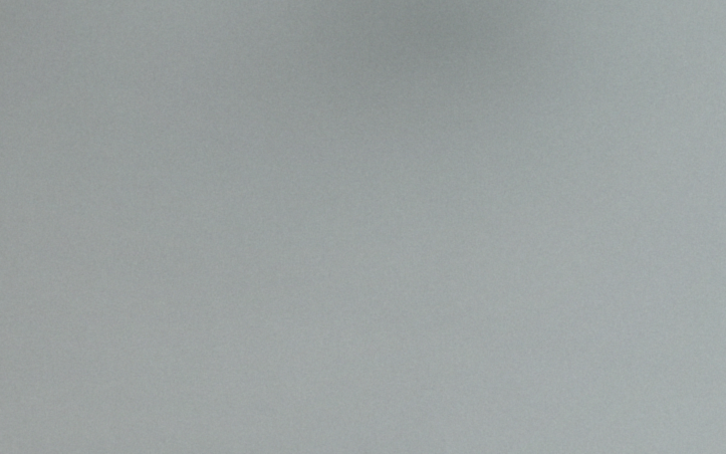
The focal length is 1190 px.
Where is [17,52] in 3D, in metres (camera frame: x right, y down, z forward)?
(-0.110, -0.056, 0.392)

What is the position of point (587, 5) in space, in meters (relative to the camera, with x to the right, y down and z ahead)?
(0.074, -0.073, 0.391)

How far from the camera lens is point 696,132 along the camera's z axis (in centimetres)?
34.7

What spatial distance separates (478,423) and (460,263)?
0.169 ft

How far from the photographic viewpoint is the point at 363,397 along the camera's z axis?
11.48 inches

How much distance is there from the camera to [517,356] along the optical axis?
0.973 feet

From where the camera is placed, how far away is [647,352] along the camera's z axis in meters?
0.295

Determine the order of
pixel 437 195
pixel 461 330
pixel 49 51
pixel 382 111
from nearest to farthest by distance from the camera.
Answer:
pixel 461 330
pixel 437 195
pixel 382 111
pixel 49 51

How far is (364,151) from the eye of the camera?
0.351m

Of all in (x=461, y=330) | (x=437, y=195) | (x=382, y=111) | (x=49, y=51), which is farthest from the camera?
(x=49, y=51)

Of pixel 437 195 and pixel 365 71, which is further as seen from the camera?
pixel 365 71

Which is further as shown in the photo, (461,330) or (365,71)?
(365,71)

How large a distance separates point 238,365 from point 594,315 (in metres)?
0.092

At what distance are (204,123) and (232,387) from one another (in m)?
0.099

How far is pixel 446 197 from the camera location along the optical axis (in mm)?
336

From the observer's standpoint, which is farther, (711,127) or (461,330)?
(711,127)

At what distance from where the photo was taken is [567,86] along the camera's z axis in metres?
0.365

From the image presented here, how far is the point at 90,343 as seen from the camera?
12.16 inches

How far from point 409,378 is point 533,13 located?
15.1 cm

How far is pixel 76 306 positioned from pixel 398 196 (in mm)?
92

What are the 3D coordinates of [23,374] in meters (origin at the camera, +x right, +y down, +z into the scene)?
(-0.085, 0.037, 0.304)

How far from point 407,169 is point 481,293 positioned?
0.051 metres

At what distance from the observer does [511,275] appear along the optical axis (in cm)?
31.5
